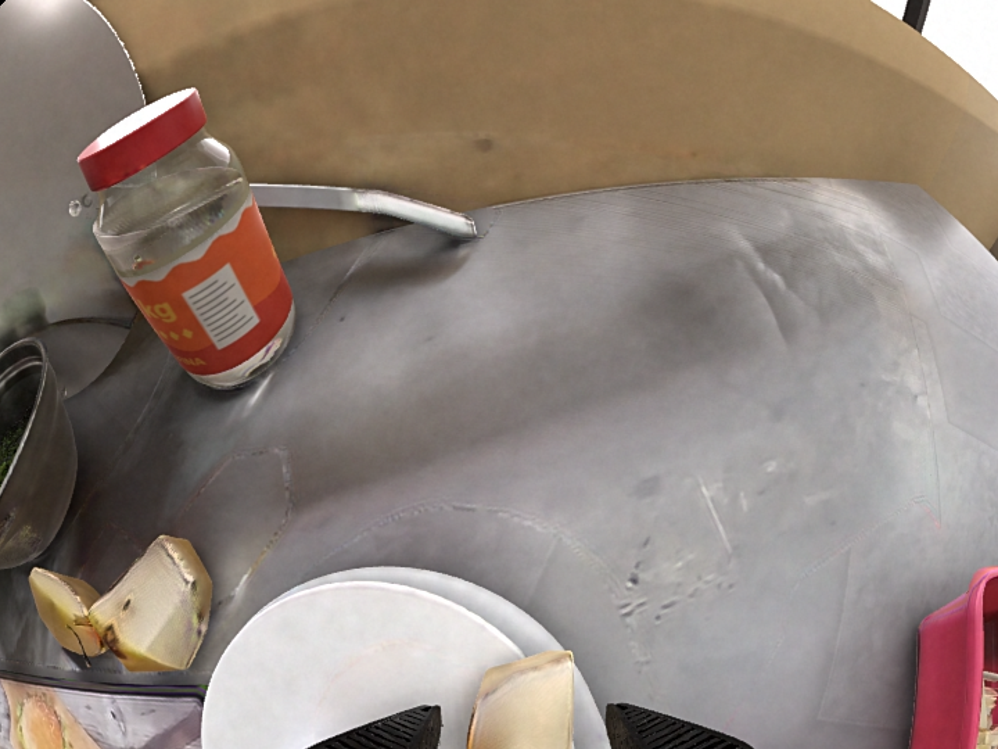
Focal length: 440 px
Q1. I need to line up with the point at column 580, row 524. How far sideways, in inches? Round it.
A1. 1 inch to the right

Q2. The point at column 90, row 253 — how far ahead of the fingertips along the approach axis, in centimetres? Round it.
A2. 7 centimetres

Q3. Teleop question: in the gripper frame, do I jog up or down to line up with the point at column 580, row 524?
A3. up

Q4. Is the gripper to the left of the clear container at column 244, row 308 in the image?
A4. nope

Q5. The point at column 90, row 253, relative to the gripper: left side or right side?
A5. left

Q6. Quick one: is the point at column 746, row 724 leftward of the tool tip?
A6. nope

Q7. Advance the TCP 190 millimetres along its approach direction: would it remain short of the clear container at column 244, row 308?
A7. nope

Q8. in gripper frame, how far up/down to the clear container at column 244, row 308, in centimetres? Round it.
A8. up by 16 centimetres

